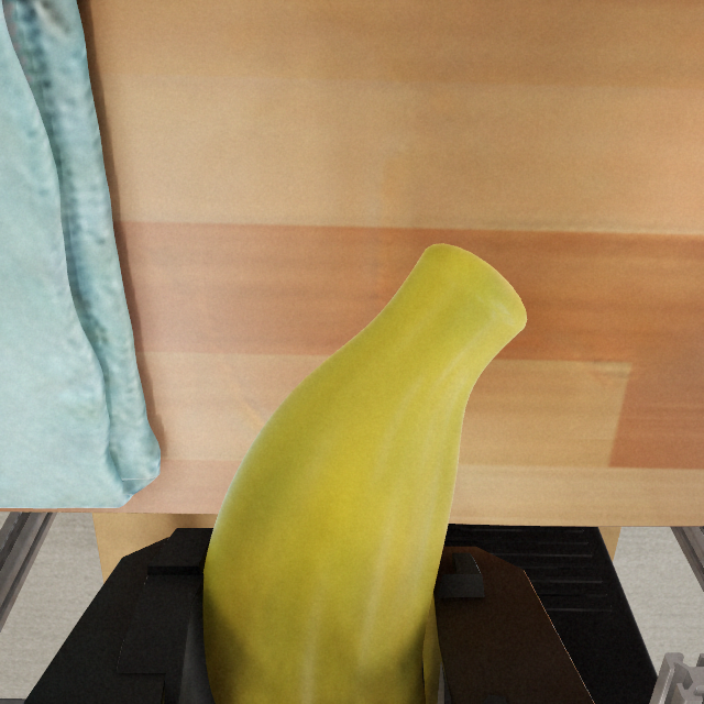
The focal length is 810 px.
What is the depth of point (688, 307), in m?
0.17
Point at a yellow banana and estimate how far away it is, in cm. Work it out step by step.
Location: (355, 523)
Edge pixels: (247, 451), (452, 505)
Apparent size = √((452 - 247)² + (505 - 451)²) = 212 px
Physical size ≈ 2.5 cm
Distance = focal length · physical size / apparent size = 810 · 2.5 / 212 = 9.6 cm
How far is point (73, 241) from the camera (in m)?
0.16
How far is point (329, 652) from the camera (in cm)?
9.1
